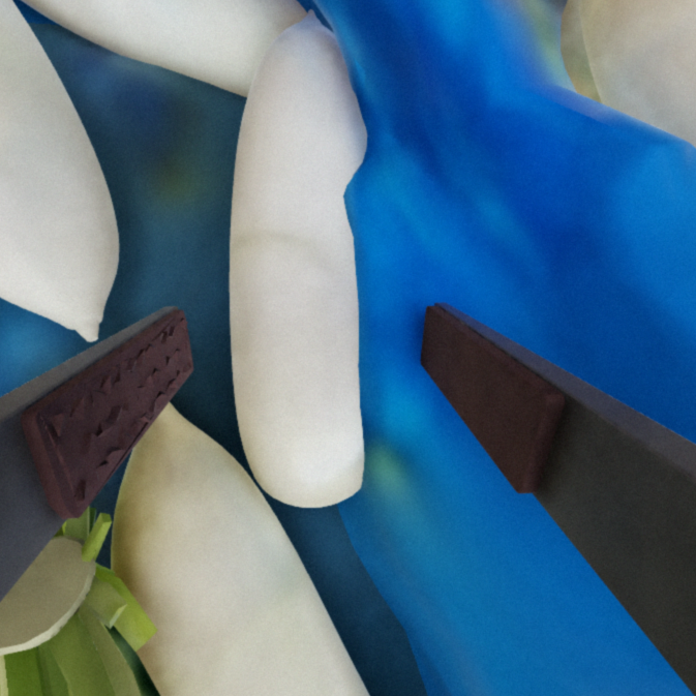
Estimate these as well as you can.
point (402, 306) distance from viewpoint ... 4.2 inches
more distant of point (77, 653) / point (49, 223) ... Point (49, 223)
range to point (375, 20) ... 3.7 inches
